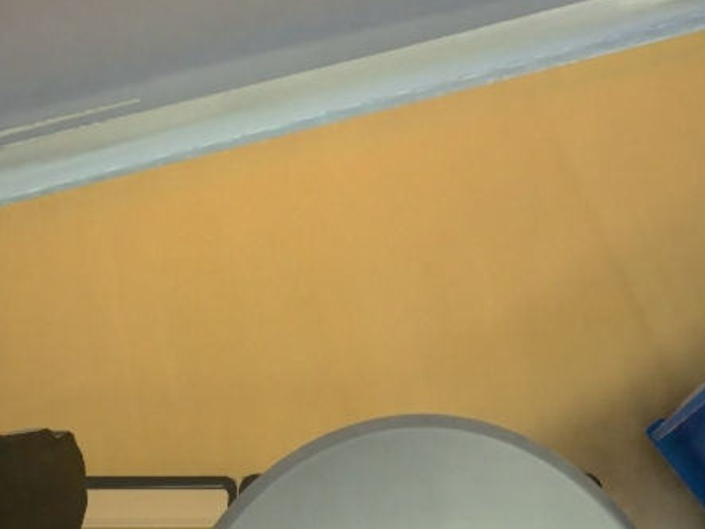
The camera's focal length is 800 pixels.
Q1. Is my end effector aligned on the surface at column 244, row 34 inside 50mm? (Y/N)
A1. N

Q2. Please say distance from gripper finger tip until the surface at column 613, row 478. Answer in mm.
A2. 162mm

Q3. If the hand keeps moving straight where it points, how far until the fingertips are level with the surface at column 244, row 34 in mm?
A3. 228mm

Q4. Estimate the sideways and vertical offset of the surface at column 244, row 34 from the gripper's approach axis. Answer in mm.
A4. Left by 64mm, down by 29mm

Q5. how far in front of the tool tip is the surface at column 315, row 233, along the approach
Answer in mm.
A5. 164mm

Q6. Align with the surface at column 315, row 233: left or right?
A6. Left

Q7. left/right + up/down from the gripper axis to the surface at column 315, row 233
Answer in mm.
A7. Left by 34mm, down by 77mm

